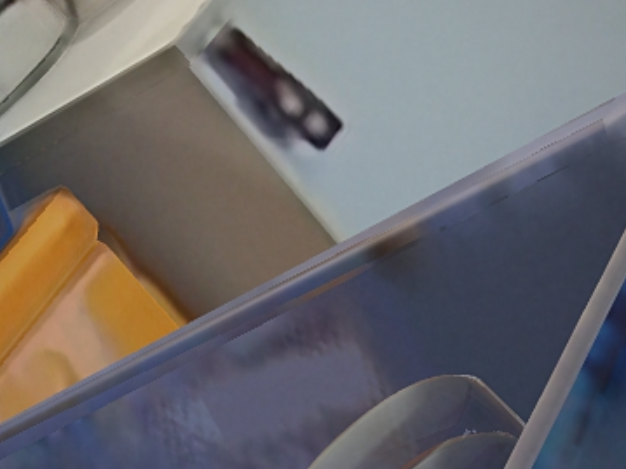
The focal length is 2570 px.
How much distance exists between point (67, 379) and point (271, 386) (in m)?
1.47

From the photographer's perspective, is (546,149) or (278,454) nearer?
(546,149)

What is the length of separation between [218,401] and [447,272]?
7.8 centimetres

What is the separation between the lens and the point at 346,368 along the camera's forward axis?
59.7 cm

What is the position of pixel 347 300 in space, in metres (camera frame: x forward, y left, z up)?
(0.591, -0.008, -0.015)

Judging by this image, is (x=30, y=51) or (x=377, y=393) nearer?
(x=377, y=393)

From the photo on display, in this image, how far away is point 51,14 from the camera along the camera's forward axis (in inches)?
95.05

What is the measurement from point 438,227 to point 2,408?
4.834 ft

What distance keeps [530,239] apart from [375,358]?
54mm

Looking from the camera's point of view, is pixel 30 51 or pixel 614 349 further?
pixel 30 51

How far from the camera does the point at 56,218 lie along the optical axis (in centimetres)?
210.2

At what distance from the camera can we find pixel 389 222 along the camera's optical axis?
58.6 cm

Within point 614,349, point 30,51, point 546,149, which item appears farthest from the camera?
point 30,51

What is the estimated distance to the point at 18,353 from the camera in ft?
6.70

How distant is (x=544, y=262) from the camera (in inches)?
21.99

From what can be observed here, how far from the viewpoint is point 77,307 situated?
209.7 cm

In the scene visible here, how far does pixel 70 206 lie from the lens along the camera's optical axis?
6.943ft

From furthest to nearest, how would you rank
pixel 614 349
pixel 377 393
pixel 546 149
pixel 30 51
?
pixel 30 51
pixel 377 393
pixel 546 149
pixel 614 349

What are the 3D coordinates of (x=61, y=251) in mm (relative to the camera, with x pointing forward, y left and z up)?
(2094, 204, -14)

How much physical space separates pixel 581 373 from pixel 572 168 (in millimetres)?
113

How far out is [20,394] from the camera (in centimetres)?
202.9

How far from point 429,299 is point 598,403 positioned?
0.14 m

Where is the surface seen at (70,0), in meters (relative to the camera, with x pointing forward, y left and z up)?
(2.429, 0.229, 0.220)
